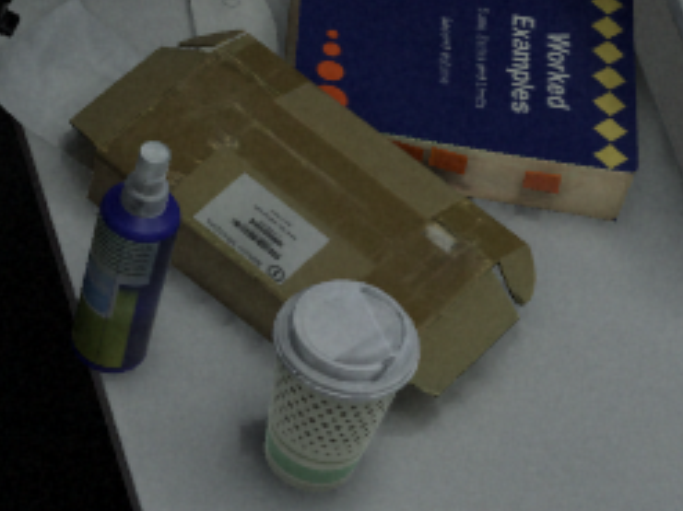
Find the depth of the purple spray bottle at (123, 310). Give it in m. Leave out the unit.
Answer:
2.19
How far from the camera would you say the paper cup at (335, 443) is, in m? Leave out the unit.
Answer:
2.17
Work out how far the purple spray bottle at (123, 310) is from the surface at (678, 319). Give it in m. Leave out the unit.
Answer:
0.41
how far the surface at (194, 459) from the paper cup at (335, 443)
Give it in m. Leave out the unit.
Answer:
0.10
Camera distance of the surface at (485, 302), in m? Leave out the unit.
Answer:
2.28
From where this photo was taken, how far away is the surface at (150, 426), in m? Leave out the unit.
Answer:
2.22
